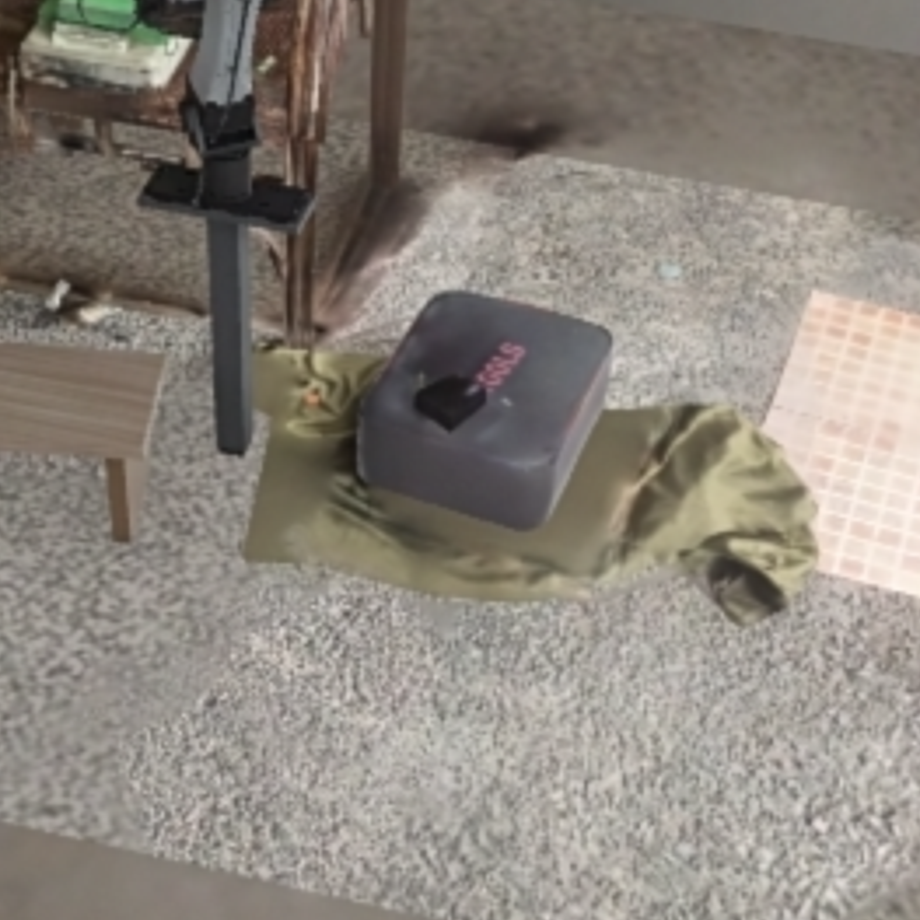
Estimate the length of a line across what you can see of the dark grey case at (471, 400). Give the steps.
Real size ≈ 29.7 cm
Edge pixels: (381, 372), (587, 436)
Size in the image = √((587 - 381)² + (436 - 372)²) = 216 px
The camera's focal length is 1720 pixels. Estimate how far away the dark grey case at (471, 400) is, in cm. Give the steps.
Depth = focal length · real size / size in the image = 1720 · 29.7 / 216 = 236.5 cm
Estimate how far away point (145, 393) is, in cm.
223.3
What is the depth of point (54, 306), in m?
2.645
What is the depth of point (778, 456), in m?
2.503
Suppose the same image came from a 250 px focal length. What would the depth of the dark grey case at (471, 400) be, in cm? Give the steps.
Depth = focal length · real size / size in the image = 250 · 29.7 / 216 = 34.4 cm
